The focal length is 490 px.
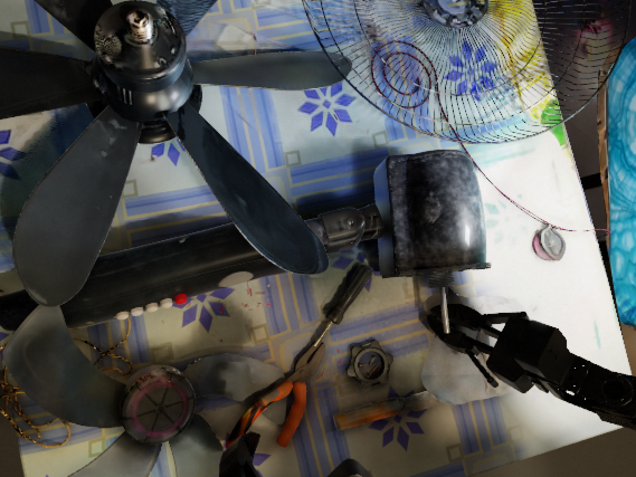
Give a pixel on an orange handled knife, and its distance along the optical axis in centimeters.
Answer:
[354, 417], 69.1 centimeters

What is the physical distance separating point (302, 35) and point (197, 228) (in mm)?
329

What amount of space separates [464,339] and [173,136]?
0.473 m

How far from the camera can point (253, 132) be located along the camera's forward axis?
0.713 m

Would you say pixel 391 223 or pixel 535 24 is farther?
pixel 535 24

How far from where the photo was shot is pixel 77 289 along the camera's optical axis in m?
0.551

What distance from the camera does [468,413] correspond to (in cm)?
74.3

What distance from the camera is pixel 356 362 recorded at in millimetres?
702

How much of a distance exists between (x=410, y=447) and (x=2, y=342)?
581mm

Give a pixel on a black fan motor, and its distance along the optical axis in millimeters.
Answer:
[447, 226], 622 millimeters

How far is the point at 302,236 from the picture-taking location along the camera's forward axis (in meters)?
0.617

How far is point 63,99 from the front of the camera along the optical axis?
0.579 m

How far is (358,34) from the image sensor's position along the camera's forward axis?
2.475 ft

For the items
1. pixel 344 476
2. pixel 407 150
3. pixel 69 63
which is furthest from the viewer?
pixel 407 150

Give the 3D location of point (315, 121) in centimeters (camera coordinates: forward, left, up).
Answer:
(73.2, 0.4, 17.4)

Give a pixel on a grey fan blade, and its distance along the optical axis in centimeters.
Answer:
[157, 398], 61.5 centimeters

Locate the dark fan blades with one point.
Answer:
(154, 75)

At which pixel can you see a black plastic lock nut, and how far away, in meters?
(363, 380), 0.702 meters

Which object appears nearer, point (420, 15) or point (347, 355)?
point (347, 355)

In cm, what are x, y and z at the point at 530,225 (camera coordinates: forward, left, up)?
(78.5, -32.8, 2.1)

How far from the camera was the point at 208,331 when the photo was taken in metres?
0.680

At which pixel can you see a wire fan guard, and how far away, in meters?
(453, 18), 0.761 meters

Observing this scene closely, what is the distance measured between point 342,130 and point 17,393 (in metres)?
0.566
